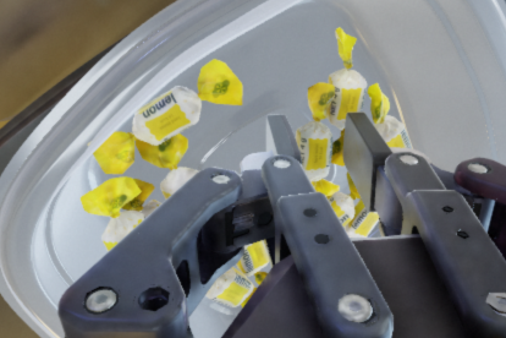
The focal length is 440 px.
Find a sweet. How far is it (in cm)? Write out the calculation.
Position in the image: (214, 76)
Edge pixels: (100, 166), (235, 76)
Apparent size = √((235 - 100)² + (166 - 76)²) = 162 px
True size ≈ 5.8 cm
Depth = focal length · true size / apparent size = 440 · 5.8 / 162 = 15.8 cm
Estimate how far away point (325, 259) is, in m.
0.084
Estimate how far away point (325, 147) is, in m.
0.178
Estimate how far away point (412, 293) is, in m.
0.084
